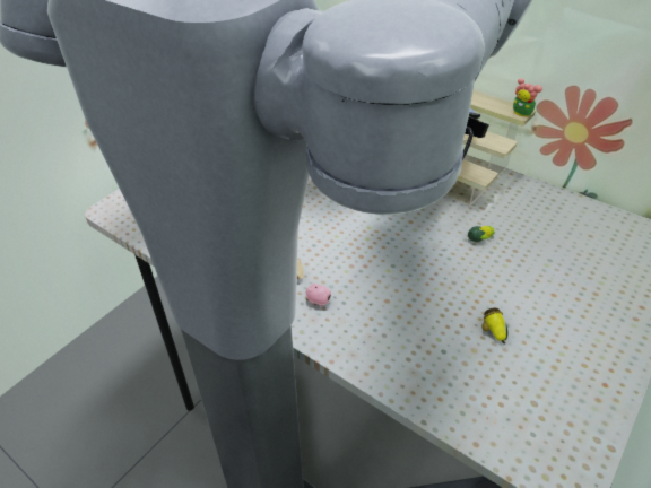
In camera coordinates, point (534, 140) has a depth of 113 cm.
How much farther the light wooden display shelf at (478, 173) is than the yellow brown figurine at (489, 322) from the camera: 22 cm.
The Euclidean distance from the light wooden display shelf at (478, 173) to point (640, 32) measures 34 cm.
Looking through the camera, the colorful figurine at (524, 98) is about 105 cm away.
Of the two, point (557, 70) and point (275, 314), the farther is point (557, 70).
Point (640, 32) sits 91 cm from the camera.
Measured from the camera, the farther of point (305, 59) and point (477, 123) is point (477, 123).
